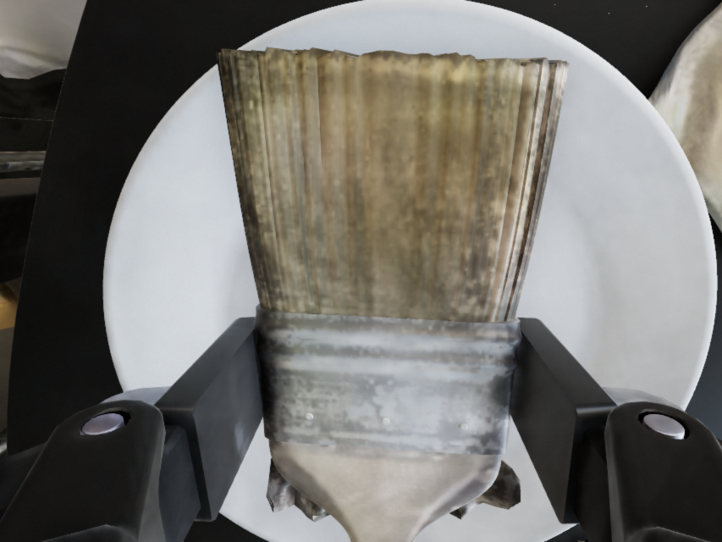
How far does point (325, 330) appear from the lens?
3.28 inches

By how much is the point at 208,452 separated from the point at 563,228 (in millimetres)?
113

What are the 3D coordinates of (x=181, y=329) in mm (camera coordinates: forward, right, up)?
(134, -58, -19)

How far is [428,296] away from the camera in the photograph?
0.262 feet

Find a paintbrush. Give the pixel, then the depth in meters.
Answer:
(369, 435), 0.090 meters

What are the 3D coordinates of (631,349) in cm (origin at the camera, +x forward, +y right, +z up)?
(12.6, 9.0, -2.6)

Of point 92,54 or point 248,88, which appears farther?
point 92,54

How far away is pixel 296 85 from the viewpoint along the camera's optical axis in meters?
0.07

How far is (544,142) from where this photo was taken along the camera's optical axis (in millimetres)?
73

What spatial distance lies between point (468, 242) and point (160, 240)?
94mm

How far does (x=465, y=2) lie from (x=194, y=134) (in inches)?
3.15

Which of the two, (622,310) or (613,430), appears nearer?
(613,430)

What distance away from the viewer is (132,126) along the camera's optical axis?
0.19 metres

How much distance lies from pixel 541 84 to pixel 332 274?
53 millimetres

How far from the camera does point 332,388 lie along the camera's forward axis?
0.288 ft

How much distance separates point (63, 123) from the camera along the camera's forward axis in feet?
0.64

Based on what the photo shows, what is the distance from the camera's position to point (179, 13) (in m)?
0.18
